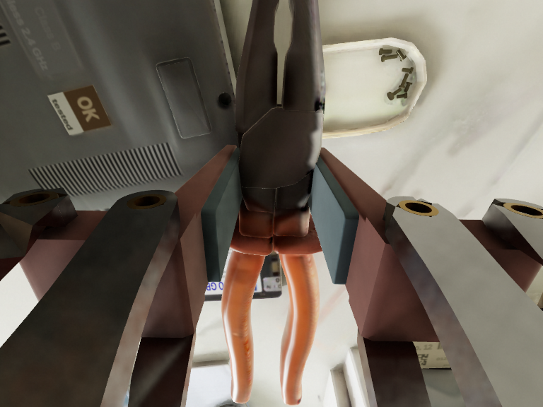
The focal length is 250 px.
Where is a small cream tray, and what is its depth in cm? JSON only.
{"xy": [349, 110], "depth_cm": 13.3}
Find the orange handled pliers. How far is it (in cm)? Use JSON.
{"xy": [279, 216], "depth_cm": 9.6}
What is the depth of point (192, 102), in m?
0.110
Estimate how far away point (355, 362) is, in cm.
20.8
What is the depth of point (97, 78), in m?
0.107
